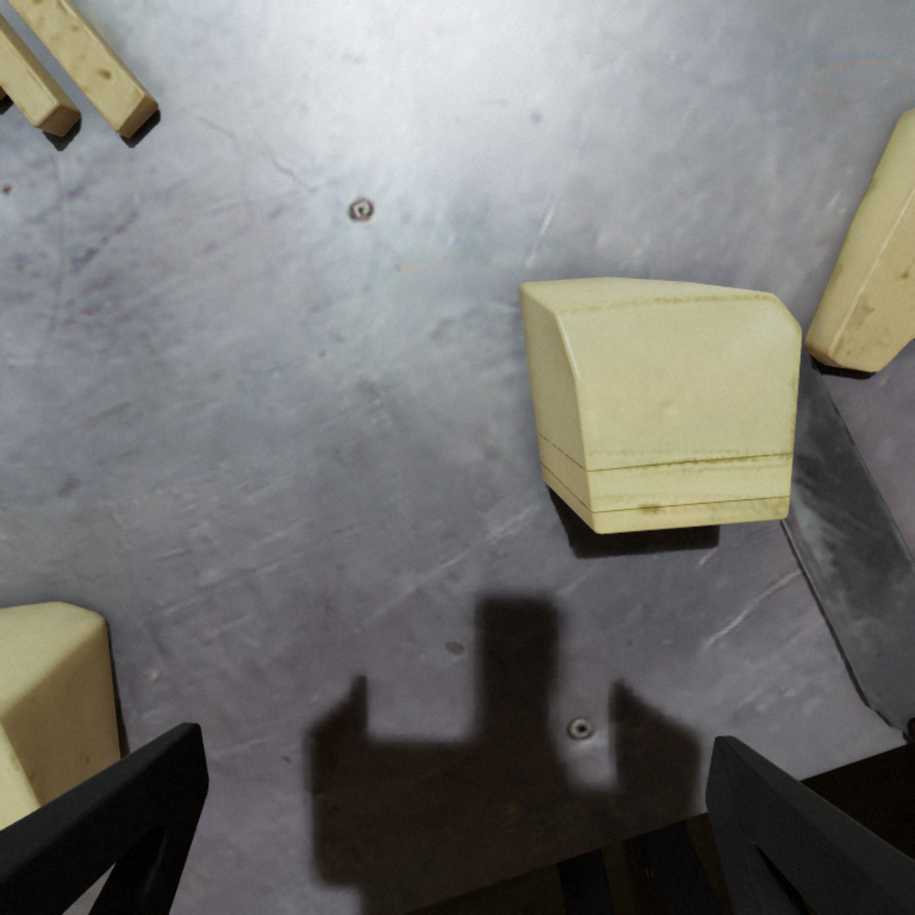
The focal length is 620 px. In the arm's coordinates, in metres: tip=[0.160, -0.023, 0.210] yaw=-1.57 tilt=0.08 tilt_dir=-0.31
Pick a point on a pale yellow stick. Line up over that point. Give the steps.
Pale yellow stick: at (58, 119)
Spot straight below the gripper: (457, 513)
Offset right in the image ≈ -0.119 m
Offset up in the image ≈ 0.126 m
Image right, in the arm's axes = (cos(yaw), sin(yaw)) = (cos(-1.57), sin(-1.57)) = (0.001, -1.000)
Image up, in the arm's axes = (-sin(yaw), cos(yaw)) = (1.000, 0.001)
Move = offset right · image right + offset up · image up = -0.119 · (0.001, -1.000) + 0.126 · (1.000, 0.001) = (0.126, 0.119) m
New position = tip + move = (0.160, -0.023) + (0.126, 0.119) = (0.286, 0.096) m
Distance to move = √(0.126² + 0.119²) = 0.173 m
Lined up already (within 0.02 m)? 0.173 ≥ 0.02, so no
